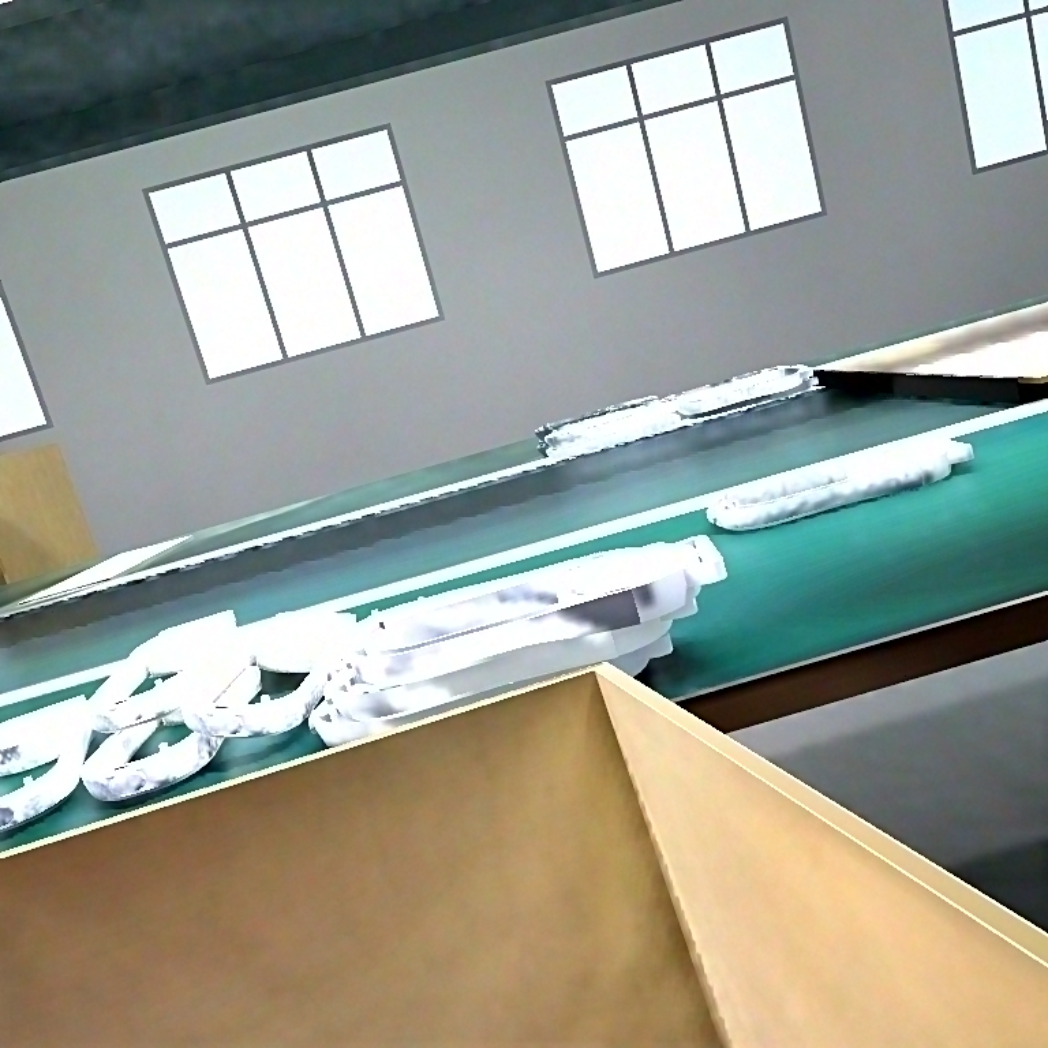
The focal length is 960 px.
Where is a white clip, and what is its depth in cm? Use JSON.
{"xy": [613, 583], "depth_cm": 45.2}
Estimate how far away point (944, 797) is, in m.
1.54
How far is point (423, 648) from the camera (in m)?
0.40
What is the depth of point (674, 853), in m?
0.30
